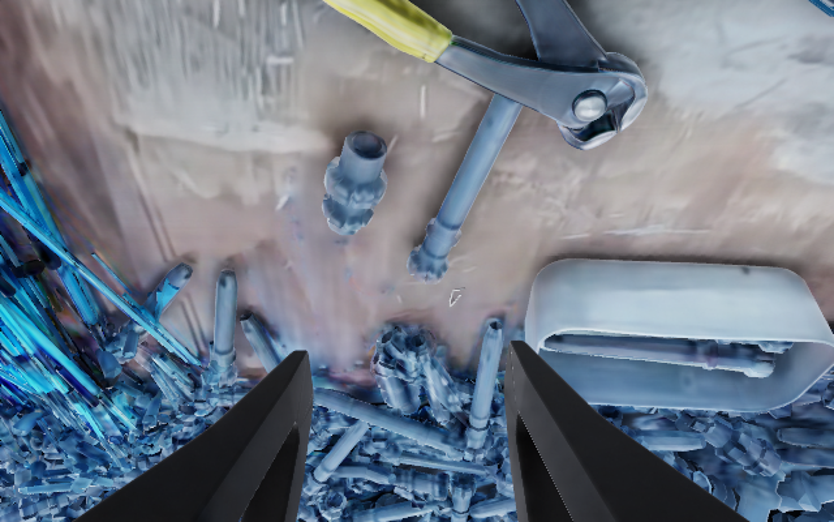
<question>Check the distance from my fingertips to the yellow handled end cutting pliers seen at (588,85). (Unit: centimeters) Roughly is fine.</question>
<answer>Around 10 cm.</answer>
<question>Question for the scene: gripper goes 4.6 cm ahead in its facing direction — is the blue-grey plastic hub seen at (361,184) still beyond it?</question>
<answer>Yes.</answer>
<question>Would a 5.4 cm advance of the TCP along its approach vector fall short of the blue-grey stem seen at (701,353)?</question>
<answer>Yes.</answer>
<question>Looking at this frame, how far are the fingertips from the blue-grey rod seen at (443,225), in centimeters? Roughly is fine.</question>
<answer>Around 11 cm.</answer>
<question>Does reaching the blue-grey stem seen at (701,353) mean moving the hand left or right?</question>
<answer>Right.</answer>
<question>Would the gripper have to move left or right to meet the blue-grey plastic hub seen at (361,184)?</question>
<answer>Left.</answer>
